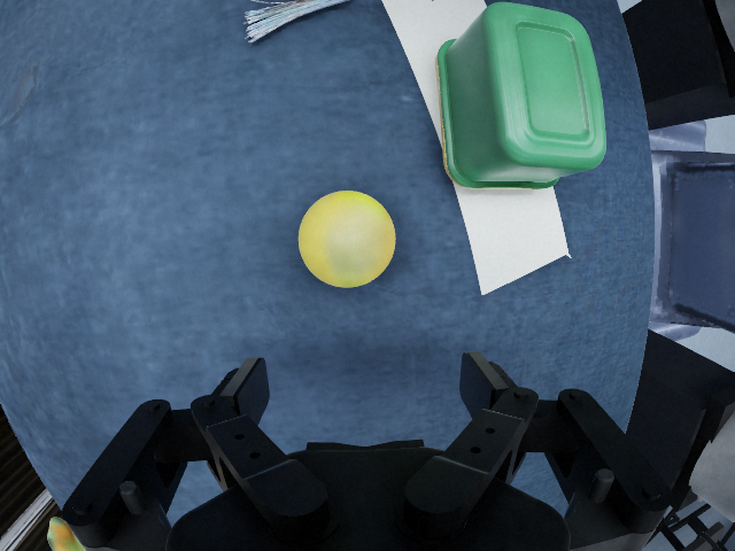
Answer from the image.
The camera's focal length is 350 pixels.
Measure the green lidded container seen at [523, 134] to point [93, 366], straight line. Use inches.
13.0

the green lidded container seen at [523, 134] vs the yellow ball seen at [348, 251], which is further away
yellow ball

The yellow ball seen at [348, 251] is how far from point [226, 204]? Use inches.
3.7

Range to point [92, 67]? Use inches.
6.8

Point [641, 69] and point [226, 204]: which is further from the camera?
point [641, 69]

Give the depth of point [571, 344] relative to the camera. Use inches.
8.7

